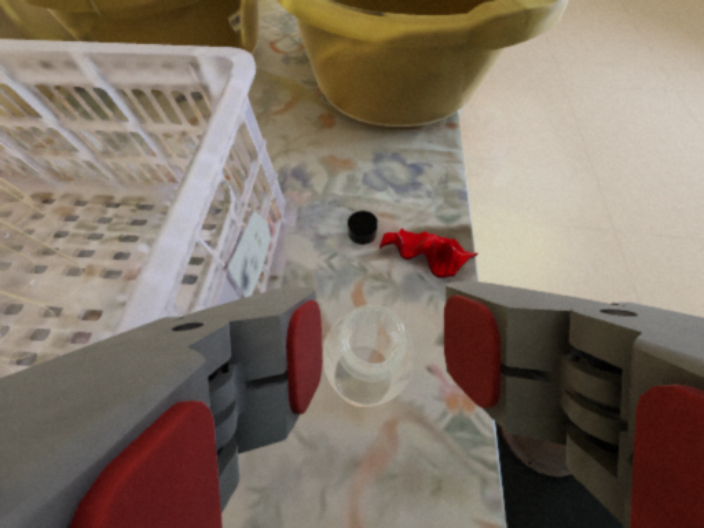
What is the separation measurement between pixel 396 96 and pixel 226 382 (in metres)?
0.398

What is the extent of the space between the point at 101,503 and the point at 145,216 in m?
0.400

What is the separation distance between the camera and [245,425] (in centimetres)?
7.2

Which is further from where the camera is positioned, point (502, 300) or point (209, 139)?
point (209, 139)

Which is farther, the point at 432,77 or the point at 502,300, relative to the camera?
the point at 432,77

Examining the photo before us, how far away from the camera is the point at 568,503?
568mm

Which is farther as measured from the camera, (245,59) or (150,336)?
(245,59)

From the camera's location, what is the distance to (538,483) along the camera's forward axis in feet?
1.913

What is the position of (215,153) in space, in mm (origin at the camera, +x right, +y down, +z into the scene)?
(-83, -67, 173)

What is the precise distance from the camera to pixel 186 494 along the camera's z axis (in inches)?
1.37

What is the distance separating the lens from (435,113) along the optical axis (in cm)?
40.4

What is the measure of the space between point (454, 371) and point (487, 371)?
2.2 centimetres

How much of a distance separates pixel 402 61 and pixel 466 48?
72 millimetres

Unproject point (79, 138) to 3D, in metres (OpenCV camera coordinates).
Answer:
(-0.293, -0.135, 0.307)

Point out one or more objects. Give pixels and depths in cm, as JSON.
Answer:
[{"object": "white plastic crate", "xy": [157, 263], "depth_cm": 14.0}, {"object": "red cloth", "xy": [446, 264], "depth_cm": 31.0}, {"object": "clear bottle", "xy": [365, 355], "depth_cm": 28.2}, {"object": "black cap", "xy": [359, 226], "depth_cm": 32.7}]

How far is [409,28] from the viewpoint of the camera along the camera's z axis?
0.273 meters

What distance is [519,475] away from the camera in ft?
1.934

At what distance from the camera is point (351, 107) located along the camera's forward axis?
0.410m
